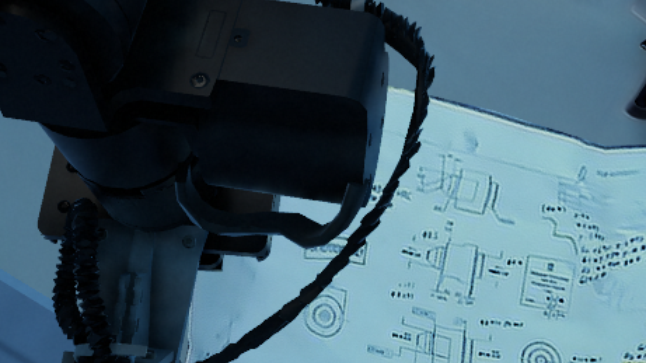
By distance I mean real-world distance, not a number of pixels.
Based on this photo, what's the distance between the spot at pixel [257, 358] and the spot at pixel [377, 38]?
24.0 centimeters
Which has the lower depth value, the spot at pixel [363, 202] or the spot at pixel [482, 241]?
the spot at pixel [363, 202]
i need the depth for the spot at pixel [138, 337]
43.0 centimeters
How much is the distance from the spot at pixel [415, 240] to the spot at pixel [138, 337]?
19.7 centimeters
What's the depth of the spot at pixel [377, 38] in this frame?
34.3 centimeters
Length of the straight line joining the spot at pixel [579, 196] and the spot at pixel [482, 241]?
6.8 centimeters
